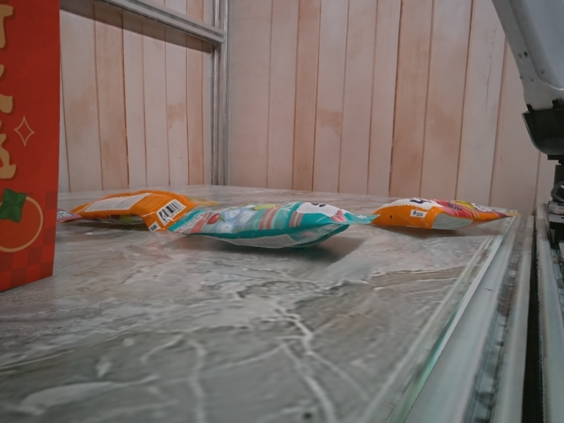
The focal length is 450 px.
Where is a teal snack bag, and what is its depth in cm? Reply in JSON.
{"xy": [326, 221], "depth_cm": 32.9}
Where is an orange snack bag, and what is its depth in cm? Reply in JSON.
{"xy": [140, 207], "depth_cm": 45.8}
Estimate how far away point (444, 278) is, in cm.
31.1
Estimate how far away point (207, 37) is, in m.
1.060
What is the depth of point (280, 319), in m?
0.220
